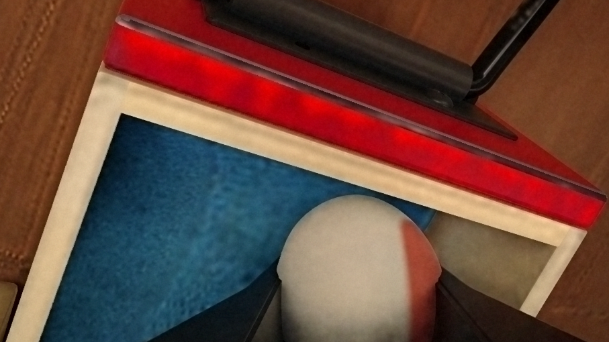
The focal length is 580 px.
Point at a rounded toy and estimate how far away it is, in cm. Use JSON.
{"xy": [346, 265], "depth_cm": 11.4}
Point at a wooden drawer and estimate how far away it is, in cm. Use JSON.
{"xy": [272, 97], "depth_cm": 10.6}
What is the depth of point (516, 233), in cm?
13.1
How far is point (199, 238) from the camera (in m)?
0.163
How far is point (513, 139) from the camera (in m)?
0.149
